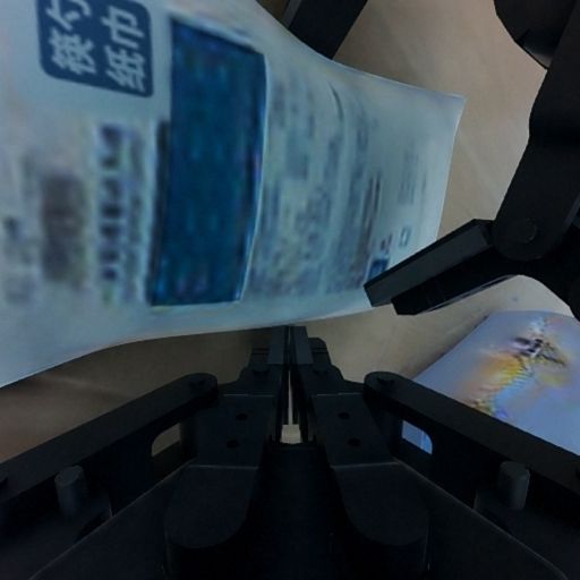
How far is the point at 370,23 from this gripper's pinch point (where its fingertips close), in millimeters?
144

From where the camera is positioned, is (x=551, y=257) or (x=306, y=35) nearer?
(x=551, y=257)

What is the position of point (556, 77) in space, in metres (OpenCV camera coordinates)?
(0.046, -0.037, 0.066)

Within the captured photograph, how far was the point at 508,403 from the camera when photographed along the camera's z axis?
21.0 centimetres

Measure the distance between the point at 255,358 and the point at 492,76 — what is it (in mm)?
239

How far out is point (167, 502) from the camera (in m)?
0.07

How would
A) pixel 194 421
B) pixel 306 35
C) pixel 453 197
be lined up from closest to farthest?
pixel 194 421 < pixel 306 35 < pixel 453 197

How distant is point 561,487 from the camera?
0.07 metres

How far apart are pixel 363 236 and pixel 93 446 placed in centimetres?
9.7

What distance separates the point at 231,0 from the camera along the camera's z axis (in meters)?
0.09

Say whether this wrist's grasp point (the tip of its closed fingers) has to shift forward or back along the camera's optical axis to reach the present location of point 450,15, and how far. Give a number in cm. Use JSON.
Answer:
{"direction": "forward", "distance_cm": 4.7}

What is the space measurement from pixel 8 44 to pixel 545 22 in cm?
10.1

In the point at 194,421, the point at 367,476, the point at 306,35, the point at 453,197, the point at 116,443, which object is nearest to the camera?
the point at 367,476

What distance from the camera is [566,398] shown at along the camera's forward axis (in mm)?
224

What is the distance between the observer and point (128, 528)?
0.206 feet

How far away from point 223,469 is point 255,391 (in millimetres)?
38

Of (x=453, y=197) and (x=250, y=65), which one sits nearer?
(x=250, y=65)

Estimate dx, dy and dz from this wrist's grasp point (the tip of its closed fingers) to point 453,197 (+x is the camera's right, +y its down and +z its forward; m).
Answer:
(0.104, -0.085, 0.090)

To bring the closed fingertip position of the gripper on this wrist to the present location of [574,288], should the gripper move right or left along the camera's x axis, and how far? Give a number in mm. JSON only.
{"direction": "right", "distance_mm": 53}

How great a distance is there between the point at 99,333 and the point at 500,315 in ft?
1.01

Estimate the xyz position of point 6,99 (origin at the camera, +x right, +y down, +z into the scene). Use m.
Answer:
(-0.054, -0.036, 0.073)

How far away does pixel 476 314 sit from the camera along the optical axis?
1.007ft

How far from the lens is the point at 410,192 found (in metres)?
0.14

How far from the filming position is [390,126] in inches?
5.01

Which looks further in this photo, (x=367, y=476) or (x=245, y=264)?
(x=245, y=264)

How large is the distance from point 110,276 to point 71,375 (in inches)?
1.74

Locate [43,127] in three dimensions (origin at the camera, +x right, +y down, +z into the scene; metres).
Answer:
(-0.048, -0.032, 0.075)
